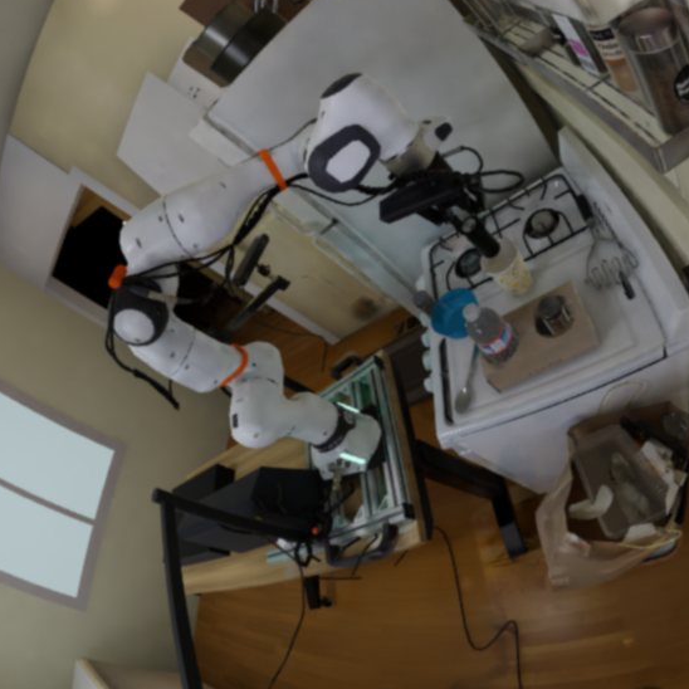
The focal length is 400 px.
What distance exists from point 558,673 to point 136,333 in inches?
67.12

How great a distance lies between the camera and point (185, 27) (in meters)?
1.194

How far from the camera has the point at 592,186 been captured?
0.707 m

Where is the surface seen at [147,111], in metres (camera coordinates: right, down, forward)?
(-0.950, -1.120, 1.510)

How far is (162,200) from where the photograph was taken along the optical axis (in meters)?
0.521

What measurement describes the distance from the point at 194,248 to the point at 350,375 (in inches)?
29.44

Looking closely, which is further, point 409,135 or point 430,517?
point 430,517

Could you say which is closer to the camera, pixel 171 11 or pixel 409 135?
pixel 409 135

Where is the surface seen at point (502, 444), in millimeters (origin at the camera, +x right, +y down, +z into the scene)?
(369, 238, 860)

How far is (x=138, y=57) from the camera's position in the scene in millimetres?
1281

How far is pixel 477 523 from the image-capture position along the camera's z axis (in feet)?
5.091

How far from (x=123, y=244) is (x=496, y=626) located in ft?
5.745

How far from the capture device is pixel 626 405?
69.7cm

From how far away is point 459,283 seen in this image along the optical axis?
1.036m

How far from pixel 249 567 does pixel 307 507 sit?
417 millimetres

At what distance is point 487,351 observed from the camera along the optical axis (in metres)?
0.662

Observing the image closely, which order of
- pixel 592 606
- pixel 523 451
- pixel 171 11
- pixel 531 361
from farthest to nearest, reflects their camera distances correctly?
pixel 171 11 > pixel 592 606 > pixel 523 451 > pixel 531 361
